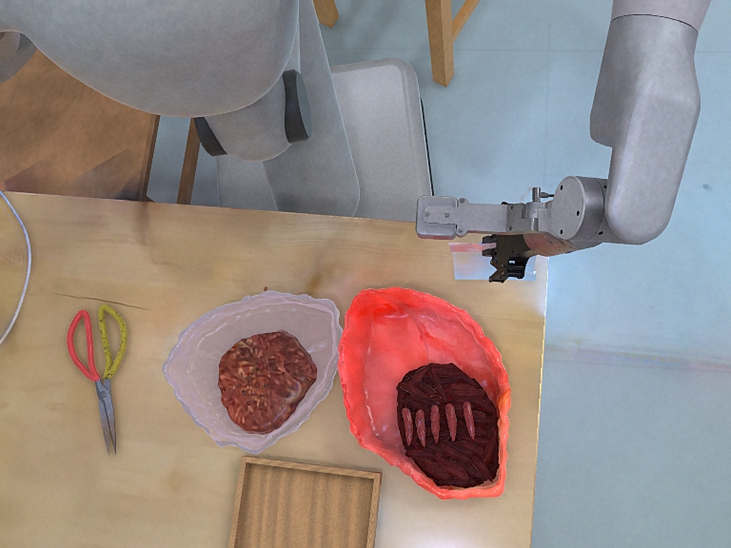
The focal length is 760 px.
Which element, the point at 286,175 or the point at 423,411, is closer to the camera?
the point at 423,411

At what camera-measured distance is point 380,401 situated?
43.00 inches

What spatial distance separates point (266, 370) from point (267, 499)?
0.598ft

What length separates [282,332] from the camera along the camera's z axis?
3.670 ft

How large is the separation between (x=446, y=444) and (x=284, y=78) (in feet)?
1.83

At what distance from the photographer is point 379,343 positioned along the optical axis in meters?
1.11

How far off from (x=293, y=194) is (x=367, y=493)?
2.087 feet

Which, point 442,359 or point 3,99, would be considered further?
point 3,99

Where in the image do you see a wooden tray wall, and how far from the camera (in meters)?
(375, 503), 1.043 meters

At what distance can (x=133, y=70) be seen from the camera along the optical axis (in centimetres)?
75.2

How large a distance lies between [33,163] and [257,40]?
3.349 ft

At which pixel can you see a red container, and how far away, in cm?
[383,331], 111.3 cm

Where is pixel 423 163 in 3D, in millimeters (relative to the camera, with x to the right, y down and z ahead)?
(126, -242, 1663)

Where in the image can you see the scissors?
[107,402]

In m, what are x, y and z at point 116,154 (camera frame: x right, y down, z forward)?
(-0.513, -0.246, 1.568)

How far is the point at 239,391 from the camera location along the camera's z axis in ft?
3.63

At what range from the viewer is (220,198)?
170.7 cm

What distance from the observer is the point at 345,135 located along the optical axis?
1478 millimetres

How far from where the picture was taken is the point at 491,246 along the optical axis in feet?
3.11
